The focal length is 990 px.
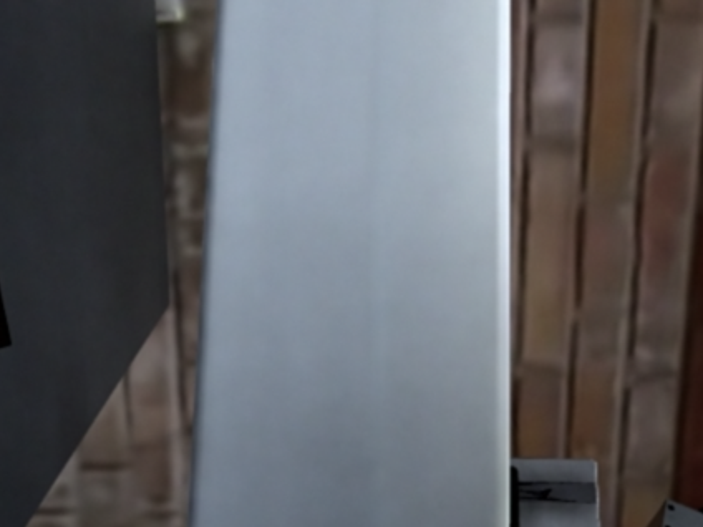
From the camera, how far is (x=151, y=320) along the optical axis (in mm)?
968

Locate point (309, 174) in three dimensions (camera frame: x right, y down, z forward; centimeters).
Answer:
(-0.3, -0.7, 7.2)

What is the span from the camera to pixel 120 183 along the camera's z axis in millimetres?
845

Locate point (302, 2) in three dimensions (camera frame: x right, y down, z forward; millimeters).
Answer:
(-4, -20, 75)

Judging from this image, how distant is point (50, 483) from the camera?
2.296ft

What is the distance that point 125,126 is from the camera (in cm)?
85.5

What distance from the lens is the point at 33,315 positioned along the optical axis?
656 mm

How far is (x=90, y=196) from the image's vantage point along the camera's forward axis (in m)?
0.765

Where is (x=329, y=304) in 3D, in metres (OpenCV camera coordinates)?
(-0.002, 0.003, 0.070)

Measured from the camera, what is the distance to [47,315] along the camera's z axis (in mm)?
681

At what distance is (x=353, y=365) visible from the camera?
0.226ft

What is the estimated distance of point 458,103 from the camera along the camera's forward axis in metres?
0.073
